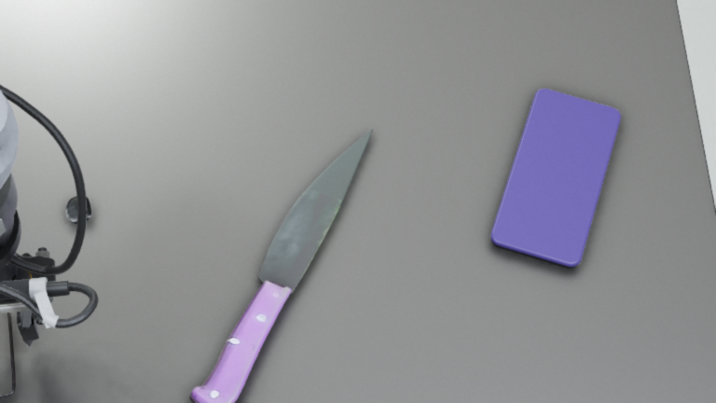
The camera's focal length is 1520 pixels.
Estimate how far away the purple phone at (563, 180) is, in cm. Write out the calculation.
Physical size: about 7.3 cm
Opposite edges: (512, 165), (600, 191)
Size in pixels = sqrt((600 - 512)^2 + (191 - 165)^2) = 92 px
Depth = focal length * physical size / size in pixels = 1520 * 7.3 / 92 = 120.6 cm
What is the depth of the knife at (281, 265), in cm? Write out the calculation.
Physical size: about 3.4 cm
Opposite edges: (265, 256), (302, 276)
Size in pixels = sqrt((302 - 265)^2 + (276 - 256)^2) = 42 px
Depth = focal length * physical size / size in pixels = 1520 * 3.4 / 42 = 123.0 cm
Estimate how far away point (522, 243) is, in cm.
119.9
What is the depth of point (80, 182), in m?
0.933
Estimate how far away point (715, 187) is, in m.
2.133
